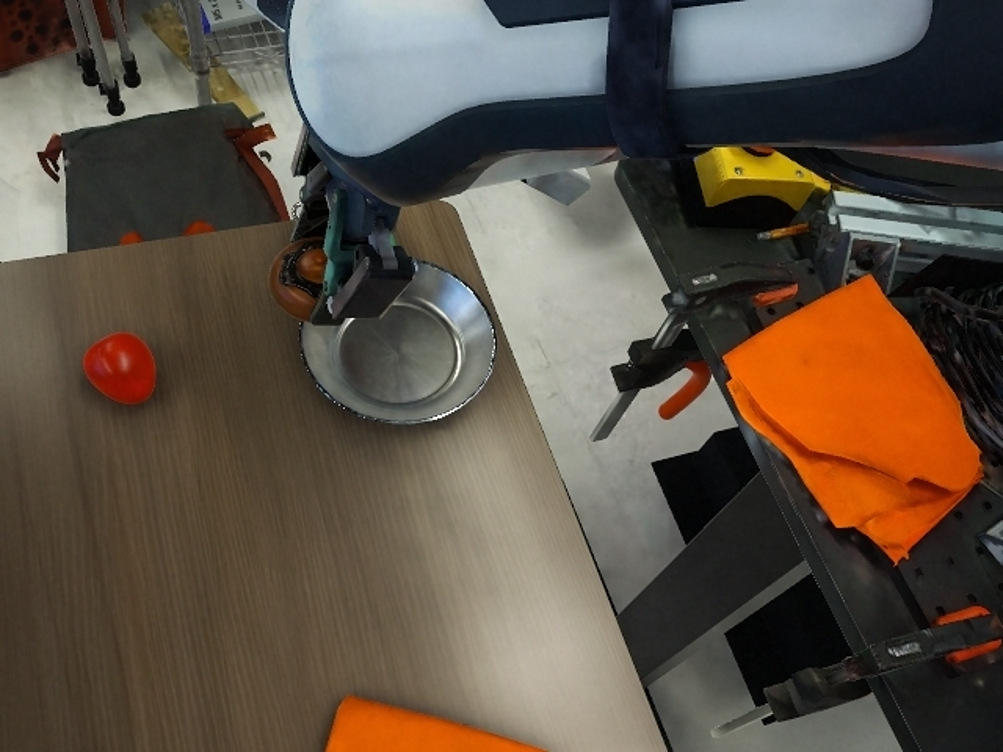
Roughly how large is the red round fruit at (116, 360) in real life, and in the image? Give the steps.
Real span: about 4.6 cm
Endpoints: (97, 341), (150, 394)
Span in pixels = sqrt((150 - 97)^2 + (394 - 341)^2) = 75 px
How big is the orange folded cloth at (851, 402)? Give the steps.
Real span: about 16.5 cm
Endpoints: (785, 317), (940, 518)
Span in pixels = sqrt((940 - 785)^2 + (518 - 317)^2) = 254 px
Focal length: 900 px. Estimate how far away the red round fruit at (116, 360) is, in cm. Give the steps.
Depth = focal length * real span / span in pixels = 900 * 4.6 / 75 = 55.2 cm
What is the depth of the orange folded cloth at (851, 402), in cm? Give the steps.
Depth = focal length * real span / span in pixels = 900 * 16.5 / 254 = 58.5 cm
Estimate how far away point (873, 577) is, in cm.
57.5
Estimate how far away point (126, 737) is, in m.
0.498
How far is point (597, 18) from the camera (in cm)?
23.5
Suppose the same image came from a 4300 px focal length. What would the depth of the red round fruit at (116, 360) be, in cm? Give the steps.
Depth = focal length * real span / span in pixels = 4300 * 4.6 / 75 = 263.7 cm
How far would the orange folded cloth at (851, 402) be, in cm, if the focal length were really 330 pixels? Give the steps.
Depth = focal length * real span / span in pixels = 330 * 16.5 / 254 = 21.4 cm
